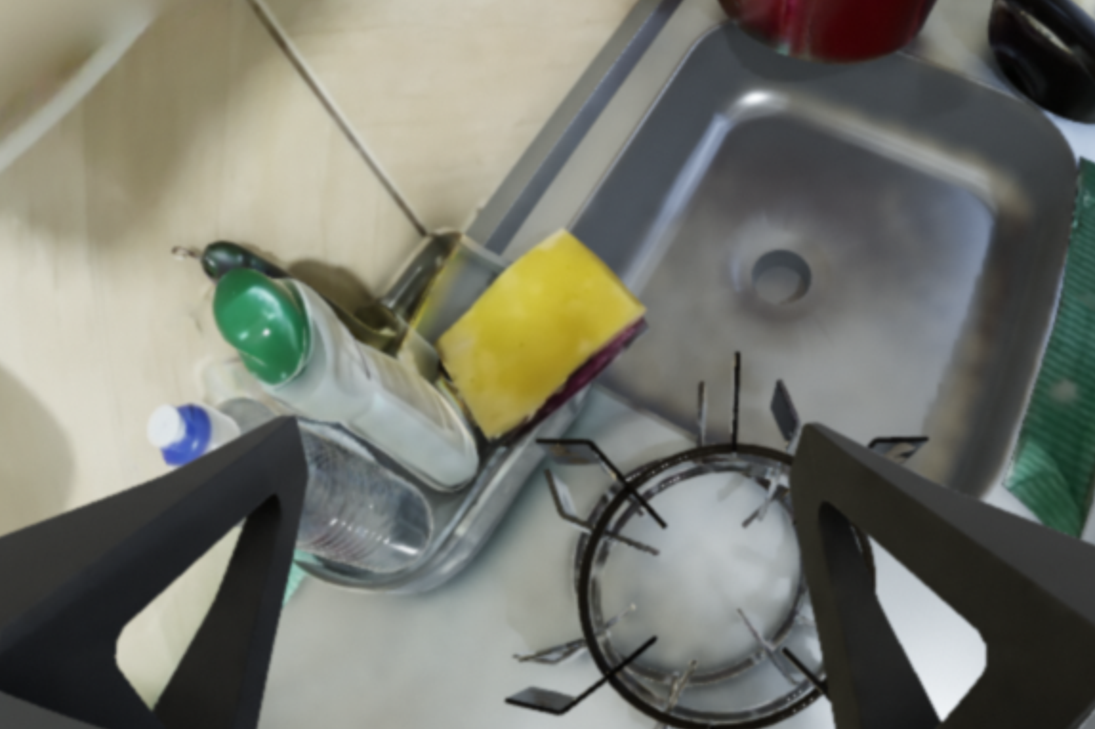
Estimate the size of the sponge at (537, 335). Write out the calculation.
Actual span ~ 12.0 cm
Edge pixels: (464, 402), (610, 270)
Span in the image = sqrt((610 - 464)**2 + (402 - 270)**2) = 197 px
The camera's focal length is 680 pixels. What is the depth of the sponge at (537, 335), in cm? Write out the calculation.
Distance = focal length * actual span / span in the image = 680 * 12.0 / 197 = 41.4 cm
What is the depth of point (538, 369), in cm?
40.0
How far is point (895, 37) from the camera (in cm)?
49.5
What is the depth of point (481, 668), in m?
0.403
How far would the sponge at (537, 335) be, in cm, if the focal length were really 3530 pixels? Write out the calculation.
Distance = focal length * actual span / span in the image = 3530 * 12.0 / 197 = 215.0 cm
